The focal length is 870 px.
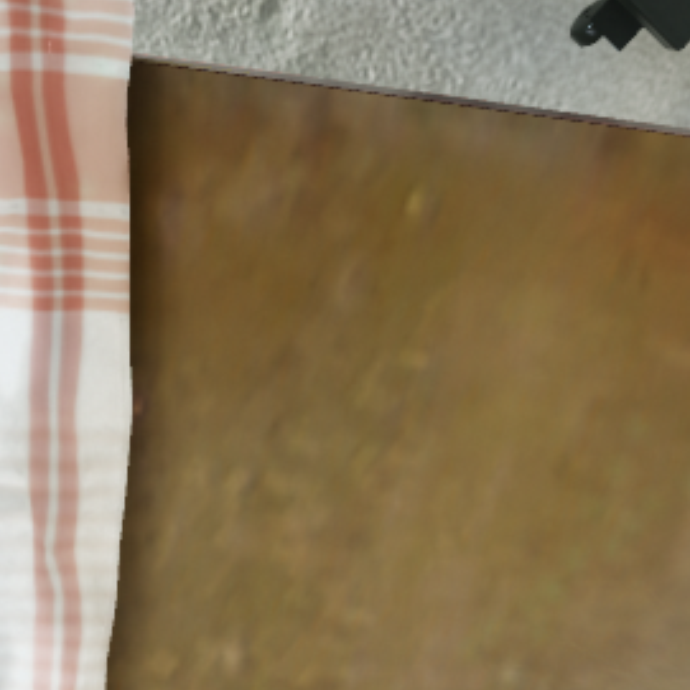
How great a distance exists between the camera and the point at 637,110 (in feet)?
3.292

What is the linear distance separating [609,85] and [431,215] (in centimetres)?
89.8

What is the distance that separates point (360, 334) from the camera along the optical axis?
165 millimetres

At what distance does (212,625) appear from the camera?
0.184 metres

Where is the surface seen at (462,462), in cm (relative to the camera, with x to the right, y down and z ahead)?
(2.1, 2.3, 18.0)

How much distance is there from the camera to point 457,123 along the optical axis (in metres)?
0.154

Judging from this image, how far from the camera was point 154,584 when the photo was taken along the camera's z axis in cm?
17.8

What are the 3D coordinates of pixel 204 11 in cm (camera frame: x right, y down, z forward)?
(-14.5, -33.5, 87.6)

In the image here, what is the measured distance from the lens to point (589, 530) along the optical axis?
0.191 metres

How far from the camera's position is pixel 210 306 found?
15.8 cm

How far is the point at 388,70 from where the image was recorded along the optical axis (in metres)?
0.935

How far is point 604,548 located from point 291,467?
0.224 feet

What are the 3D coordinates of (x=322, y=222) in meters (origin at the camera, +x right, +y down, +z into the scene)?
(-0.005, -0.021, 0.156)

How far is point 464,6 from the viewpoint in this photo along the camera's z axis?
0.927m
